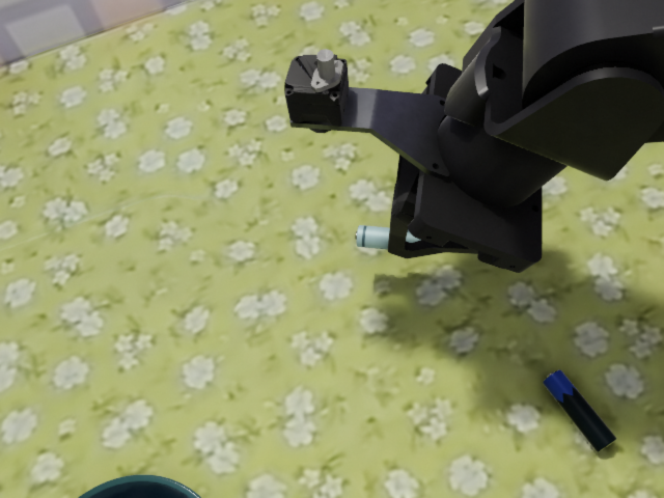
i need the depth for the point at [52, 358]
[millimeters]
I'd say 420 mm.
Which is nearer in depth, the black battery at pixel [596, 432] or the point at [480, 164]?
I'd say the point at [480, 164].
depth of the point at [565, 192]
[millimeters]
It's roughly 455 mm from the lens.
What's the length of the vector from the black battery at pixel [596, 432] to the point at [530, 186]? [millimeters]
Estimated: 166 mm.
